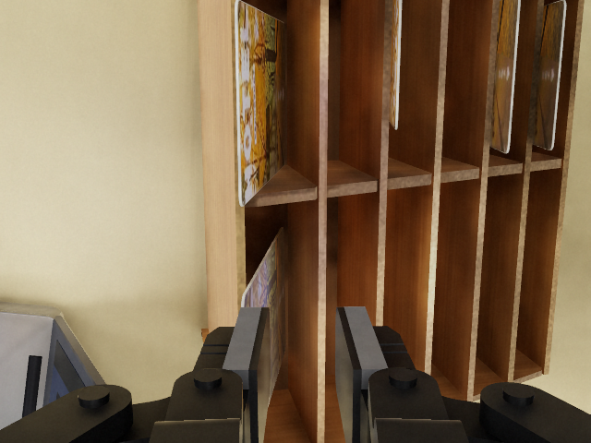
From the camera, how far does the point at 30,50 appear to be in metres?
0.299

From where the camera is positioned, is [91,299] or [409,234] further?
[91,299]

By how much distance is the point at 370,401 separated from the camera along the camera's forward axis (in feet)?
0.349

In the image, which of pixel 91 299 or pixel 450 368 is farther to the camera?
pixel 91 299

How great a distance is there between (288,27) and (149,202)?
127 millimetres

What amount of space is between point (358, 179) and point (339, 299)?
7.6 cm

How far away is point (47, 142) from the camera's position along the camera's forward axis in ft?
1.015

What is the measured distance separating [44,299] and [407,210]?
0.189 metres

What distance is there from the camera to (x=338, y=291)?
0.924 feet

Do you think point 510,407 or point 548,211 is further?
point 548,211

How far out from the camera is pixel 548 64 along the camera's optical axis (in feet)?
0.802

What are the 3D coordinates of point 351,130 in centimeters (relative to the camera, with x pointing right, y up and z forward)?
(2.2, 3.5, 25.1)

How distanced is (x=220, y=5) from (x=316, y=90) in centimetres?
4.0

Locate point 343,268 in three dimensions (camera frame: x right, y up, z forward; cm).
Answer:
(2.0, -2.0, 27.1)

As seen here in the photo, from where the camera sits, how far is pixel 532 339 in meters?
0.306

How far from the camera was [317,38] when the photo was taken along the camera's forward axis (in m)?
0.200

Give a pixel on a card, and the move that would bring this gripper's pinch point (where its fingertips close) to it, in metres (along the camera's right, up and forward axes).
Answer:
(259, 135), offset (-0.013, 0.058, 0.045)

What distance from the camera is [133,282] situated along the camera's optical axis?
13.11 inches
